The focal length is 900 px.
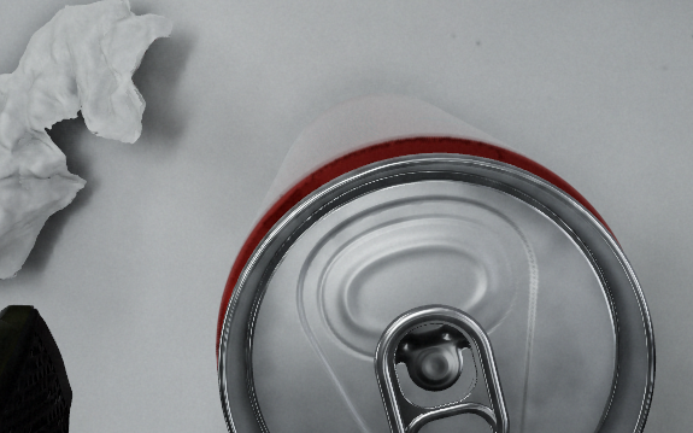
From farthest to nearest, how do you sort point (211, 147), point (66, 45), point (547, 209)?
point (211, 147) → point (66, 45) → point (547, 209)

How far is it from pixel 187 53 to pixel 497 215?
15.6cm

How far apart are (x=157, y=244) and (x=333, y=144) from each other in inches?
5.36

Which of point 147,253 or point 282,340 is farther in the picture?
point 147,253

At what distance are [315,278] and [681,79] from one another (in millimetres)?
174

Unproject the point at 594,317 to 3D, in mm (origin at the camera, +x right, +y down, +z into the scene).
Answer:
(31, 13, 113)

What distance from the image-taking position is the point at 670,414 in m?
0.267

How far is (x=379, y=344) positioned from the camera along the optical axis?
0.365 ft

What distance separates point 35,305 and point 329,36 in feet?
0.376

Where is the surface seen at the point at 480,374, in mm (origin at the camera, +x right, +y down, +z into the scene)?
(17, 20, 112)

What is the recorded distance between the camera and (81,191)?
25.4cm

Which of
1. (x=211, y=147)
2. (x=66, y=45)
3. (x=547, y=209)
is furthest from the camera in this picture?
(x=211, y=147)

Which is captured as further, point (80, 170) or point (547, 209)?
point (80, 170)

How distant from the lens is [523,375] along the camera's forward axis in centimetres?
11.4

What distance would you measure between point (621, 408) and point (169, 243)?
167 millimetres

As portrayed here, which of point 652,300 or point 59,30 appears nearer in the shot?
point 59,30

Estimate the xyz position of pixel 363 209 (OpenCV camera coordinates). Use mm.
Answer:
(2, -1, 111)

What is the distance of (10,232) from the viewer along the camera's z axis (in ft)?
0.762

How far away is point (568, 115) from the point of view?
25.1 cm

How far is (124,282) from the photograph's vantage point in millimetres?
259

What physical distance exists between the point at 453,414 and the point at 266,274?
0.029 meters

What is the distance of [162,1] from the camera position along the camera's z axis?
245mm

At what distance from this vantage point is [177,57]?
9.74 inches
